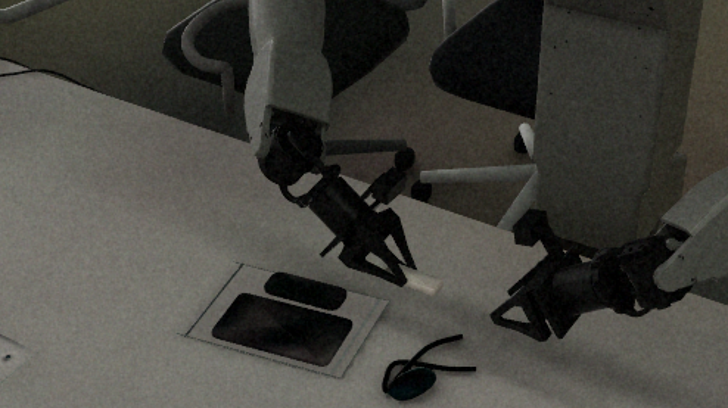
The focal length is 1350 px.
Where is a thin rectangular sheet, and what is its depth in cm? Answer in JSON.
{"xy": [224, 292], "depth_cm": 188.3}
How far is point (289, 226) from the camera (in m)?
2.008
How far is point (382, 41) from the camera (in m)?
3.069
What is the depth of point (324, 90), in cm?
175.2
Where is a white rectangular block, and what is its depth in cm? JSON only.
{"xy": [426, 287], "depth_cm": 167.9}
